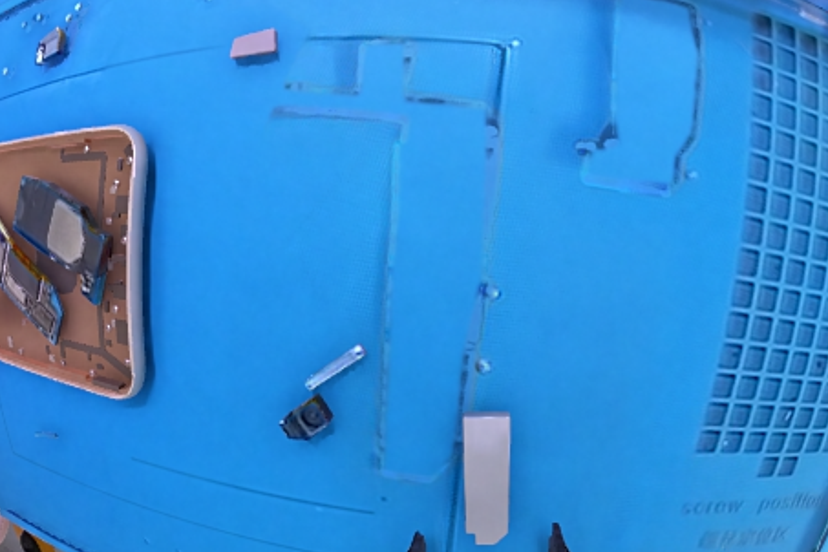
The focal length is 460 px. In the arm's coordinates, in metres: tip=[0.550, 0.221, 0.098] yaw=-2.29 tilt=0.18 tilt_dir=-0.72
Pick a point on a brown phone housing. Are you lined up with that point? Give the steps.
Brown phone housing: pixel (97, 178)
Where the gripper would land: (486, 489)
Gap right in the picture: about -0.107 m
Gap up in the picture: about 0.082 m
Picture right, in the arm's axes = (cos(yaw), sin(yaw)) = (cos(-2.29), sin(-2.29)) = (-0.659, -0.752)
Picture up, in the arm's axes = (-sin(yaw), cos(yaw)) = (0.752, -0.659)
Move = gap right * picture right + gap up * picture up = -0.107 * (-0.659, -0.752) + 0.082 * (0.752, -0.659) = (0.132, 0.026) m
Goal = tip + move = (0.550, 0.221) + (0.132, 0.026) = (0.682, 0.247) m
Length of the move = sqrt(0.132^2 + 0.026^2) = 0.135 m
Lined up (within 0.02 m)? 0.135 >= 0.02, so no
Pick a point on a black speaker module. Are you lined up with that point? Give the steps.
Black speaker module: pixel (63, 238)
Where the gripper would land: (486, 489)
Gap right in the picture: about -0.117 m
Gap up in the picture: about 0.067 m
Picture right, in the arm's axes = (cos(yaw), sin(yaw)) = (cos(-2.29), sin(-2.29)) = (-0.659, -0.752)
Picture up, in the arm's axes = (-sin(yaw), cos(yaw)) = (0.752, -0.659)
Move = gap right * picture right + gap up * picture up = -0.117 * (-0.659, -0.752) + 0.067 * (0.752, -0.659) = (0.127, 0.044) m
Goal = tip + move = (0.550, 0.221) + (0.127, 0.044) = (0.677, 0.265) m
Length of the move = sqrt(0.127^2 + 0.044^2) = 0.134 m
Lined up (within 0.02 m)? 0.134 >= 0.02, so no
